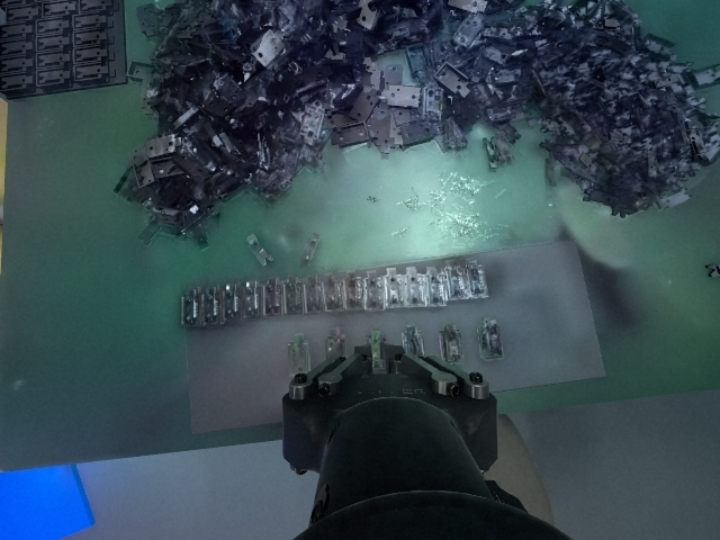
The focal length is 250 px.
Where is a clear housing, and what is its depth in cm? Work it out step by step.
Position in the image: (471, 285)
Opposite edges: (471, 258), (478, 298)
Span in the image = sqrt((478 - 471)^2 + (298 - 258)^2) = 41 px
Physical span ≈ 3.7 cm
Depth = focal length * physical span / span in the image = 250 * 3.7 / 41 = 22.6 cm
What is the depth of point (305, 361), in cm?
23.4
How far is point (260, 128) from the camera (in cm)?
25.2
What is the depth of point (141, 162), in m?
0.254
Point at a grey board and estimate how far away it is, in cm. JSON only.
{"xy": [545, 305], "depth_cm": 23.9}
